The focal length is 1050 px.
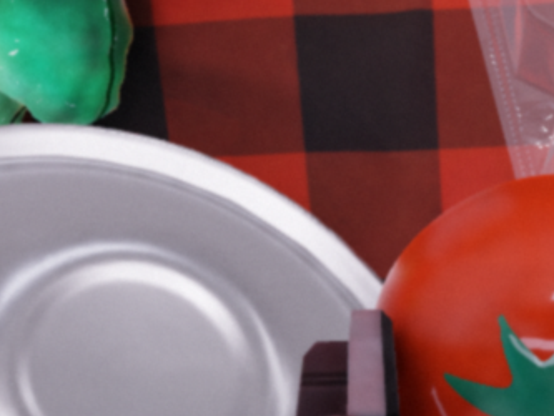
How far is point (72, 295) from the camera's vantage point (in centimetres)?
33.2

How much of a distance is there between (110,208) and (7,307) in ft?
0.175

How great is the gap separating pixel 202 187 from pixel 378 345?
0.341ft

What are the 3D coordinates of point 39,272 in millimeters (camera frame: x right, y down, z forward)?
(-75, 20, 331)

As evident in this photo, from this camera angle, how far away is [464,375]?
145 millimetres

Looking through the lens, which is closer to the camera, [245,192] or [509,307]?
[509,307]

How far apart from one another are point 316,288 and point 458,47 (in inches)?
3.15

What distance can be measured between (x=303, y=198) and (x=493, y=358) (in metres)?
0.180

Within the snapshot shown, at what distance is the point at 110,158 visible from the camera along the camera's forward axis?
0.791 ft

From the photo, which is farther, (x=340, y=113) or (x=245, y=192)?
(x=340, y=113)

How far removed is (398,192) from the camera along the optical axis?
12.45 inches

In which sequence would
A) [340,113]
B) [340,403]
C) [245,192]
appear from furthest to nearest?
[340,113]
[245,192]
[340,403]

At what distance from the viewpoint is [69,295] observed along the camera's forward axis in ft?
1.091

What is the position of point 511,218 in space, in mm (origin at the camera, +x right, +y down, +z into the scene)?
(33, 2, 147)

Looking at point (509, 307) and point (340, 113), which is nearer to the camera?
point (509, 307)

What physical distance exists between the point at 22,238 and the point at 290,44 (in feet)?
0.329

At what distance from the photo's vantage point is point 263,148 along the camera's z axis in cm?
31.6

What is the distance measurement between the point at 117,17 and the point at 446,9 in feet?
0.305

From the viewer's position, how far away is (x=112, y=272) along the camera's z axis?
0.330 meters

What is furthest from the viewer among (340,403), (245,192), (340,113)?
(340,113)

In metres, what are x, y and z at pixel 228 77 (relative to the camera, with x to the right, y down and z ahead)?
(-0.014, -0.038, 0.310)

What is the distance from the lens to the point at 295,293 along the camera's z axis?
0.311m

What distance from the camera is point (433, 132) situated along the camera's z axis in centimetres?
31.0
